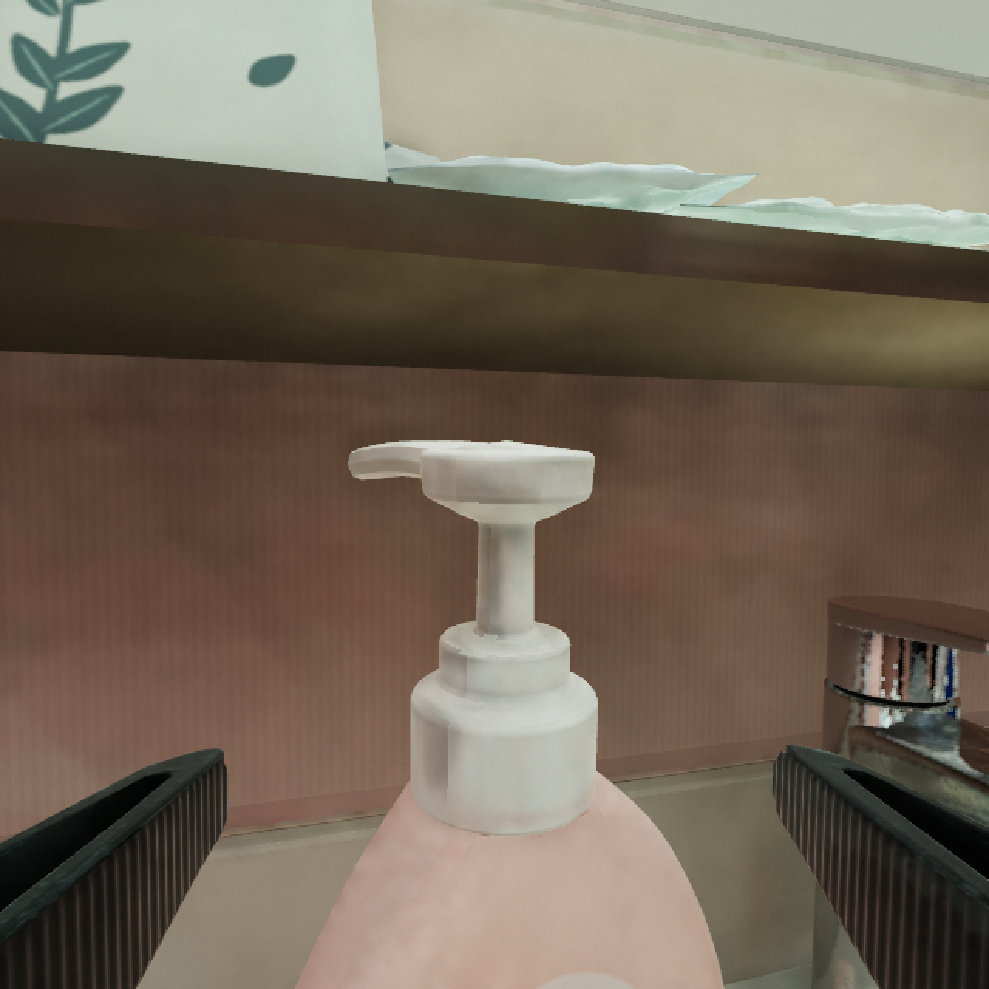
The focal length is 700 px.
**Question:** Estimate how far the point at (x=246, y=972) sits to the left or right of the gripper tips.
**Answer:** Roughly 0.085 meters to the left for the point at (x=246, y=972).

**Question:** the move, not forward, that aims the claw at the point at (x=570, y=700)?
**Answer:** Translate 0.012 meters to the right and 0.001 meters up.

**Question:** Q: lateral offset of the faucet seen at (x=880, y=645) from the end effector's fingertips.
**Answer:** 0.119 meters to the right to line up with the faucet seen at (x=880, y=645).

**Question:** How far does the TCP still need to travel forward to reach the level of the faucet seen at (x=880, y=645)?
**Answer:** Around 0.123 meters forward.

